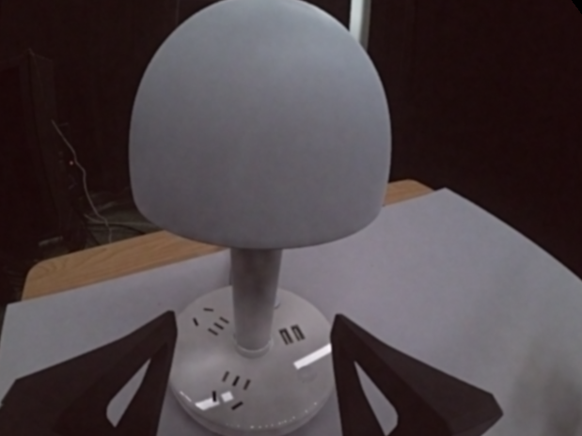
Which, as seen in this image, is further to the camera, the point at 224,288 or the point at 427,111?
the point at 427,111

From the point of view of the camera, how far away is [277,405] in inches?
4.61

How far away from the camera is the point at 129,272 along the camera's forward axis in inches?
9.77

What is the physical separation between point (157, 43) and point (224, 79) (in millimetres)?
1905

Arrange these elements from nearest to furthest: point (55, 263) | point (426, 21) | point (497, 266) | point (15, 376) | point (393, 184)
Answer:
point (15, 376) < point (55, 263) < point (497, 266) < point (393, 184) < point (426, 21)

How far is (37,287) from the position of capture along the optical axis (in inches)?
7.63

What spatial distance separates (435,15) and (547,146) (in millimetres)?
876

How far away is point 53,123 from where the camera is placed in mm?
1011

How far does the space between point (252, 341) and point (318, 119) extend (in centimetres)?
12.2

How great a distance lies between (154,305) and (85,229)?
1.456 meters

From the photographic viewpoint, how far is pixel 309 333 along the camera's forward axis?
6.45 inches

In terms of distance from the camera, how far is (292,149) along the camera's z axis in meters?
0.048

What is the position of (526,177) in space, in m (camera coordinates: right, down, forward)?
(1.087, -0.201, 0.869)

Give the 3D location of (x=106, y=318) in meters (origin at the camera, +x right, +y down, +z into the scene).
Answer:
(-0.153, 0.083, 0.172)

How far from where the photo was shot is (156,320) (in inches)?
3.35

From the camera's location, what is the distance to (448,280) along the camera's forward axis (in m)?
0.272

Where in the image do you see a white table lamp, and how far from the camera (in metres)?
(303, 139), 0.048 metres

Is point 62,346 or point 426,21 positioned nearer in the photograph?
point 62,346
